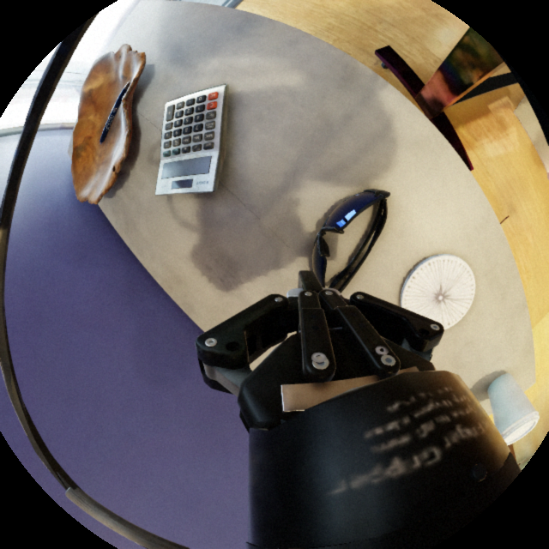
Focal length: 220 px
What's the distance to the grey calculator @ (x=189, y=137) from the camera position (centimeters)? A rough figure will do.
22 cm.
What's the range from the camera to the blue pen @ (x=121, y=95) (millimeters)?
201 mm.
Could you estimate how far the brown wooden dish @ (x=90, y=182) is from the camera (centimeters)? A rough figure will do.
29 cm.
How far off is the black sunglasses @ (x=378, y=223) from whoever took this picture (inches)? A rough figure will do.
8 in.
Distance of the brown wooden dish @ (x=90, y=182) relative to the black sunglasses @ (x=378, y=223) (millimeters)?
488 mm.
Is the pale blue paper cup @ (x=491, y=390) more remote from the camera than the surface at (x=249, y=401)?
Yes.
